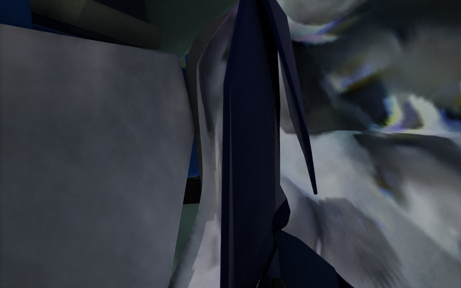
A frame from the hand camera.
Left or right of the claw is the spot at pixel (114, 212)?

Left.

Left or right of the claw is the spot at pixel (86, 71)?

Left.

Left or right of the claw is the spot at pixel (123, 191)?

Left.

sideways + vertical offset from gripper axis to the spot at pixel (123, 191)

Left: 13.9 cm; down: 4.6 cm.

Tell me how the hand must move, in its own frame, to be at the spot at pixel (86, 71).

Left: 17.9 cm; up: 7.6 cm; forward: 19.6 cm.

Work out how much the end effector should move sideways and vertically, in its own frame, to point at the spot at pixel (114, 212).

Left: 14.2 cm; down: 6.1 cm.

